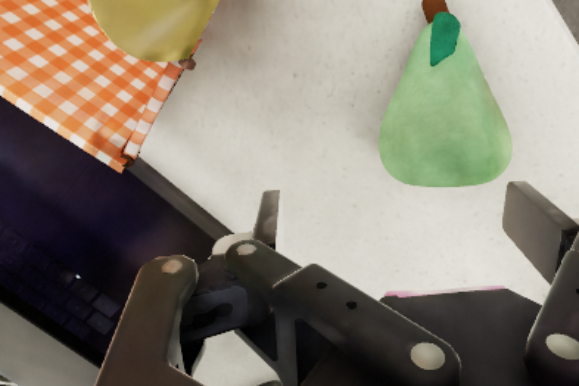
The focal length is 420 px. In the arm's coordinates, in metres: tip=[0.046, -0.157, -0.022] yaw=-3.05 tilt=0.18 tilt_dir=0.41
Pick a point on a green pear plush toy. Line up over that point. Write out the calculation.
Green pear plush toy: pixel (464, 139)
Where the gripper would land: (387, 161)
Gap right in the image ≈ 0.033 m
Gap up in the image ≈ 0.017 m
Image right, in the arm's axes = (cos(yaw), sin(yaw)) = (cos(-3.05), sin(-3.05)) = (-0.996, -0.091)
Image up, in the arm's axes = (-sin(yaw), cos(yaw)) = (0.091, -0.996)
Move = gap right × image right + gap up × image up = 0.033 × (-0.996, -0.091) + 0.017 × (0.091, -0.996) = (-0.031, -0.020) m
Goal = tip + move = (0.046, -0.157) + (-0.031, -0.020) = (0.015, -0.177) m
Distance to move = √((-0.031)² + (-0.020)²) = 0.037 m
Lined up before the move (within 0.02 m)? 0.037 ≥ 0.02, so no
